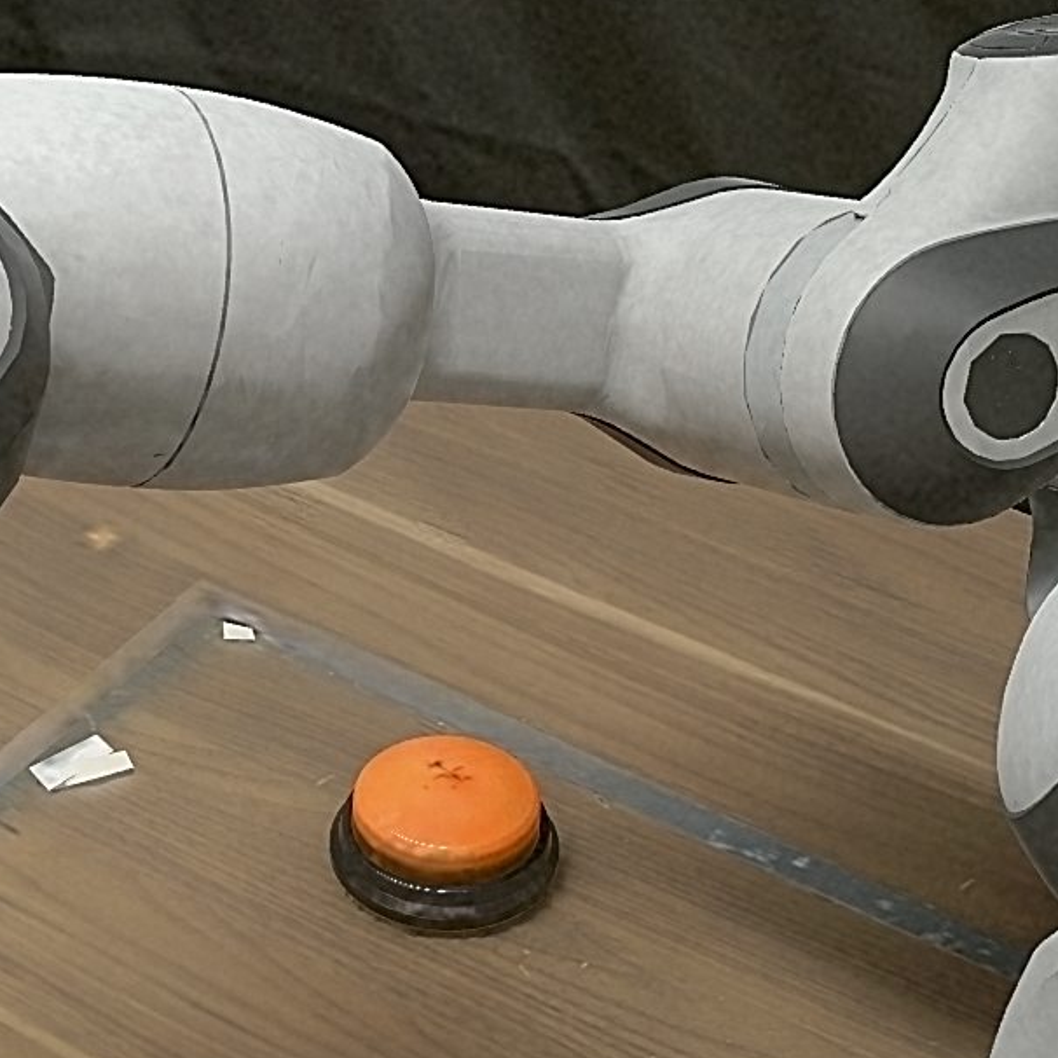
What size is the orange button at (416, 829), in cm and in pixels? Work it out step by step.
Real span: about 8.8 cm
Edges: (333, 819), (560, 848)
Span in the image = sqrt((560 - 333)^2 + (848 - 819)^2) = 229 px
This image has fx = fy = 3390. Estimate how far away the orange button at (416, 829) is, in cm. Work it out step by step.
Depth = focal length * real span / span in the image = 3390 * 8.8 / 229 = 130.3 cm
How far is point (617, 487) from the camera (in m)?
1.52
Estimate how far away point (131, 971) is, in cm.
127.2
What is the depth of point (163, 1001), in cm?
125.9
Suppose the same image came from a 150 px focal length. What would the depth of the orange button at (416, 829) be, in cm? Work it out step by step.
Depth = focal length * real span / span in the image = 150 * 8.8 / 229 = 5.8 cm
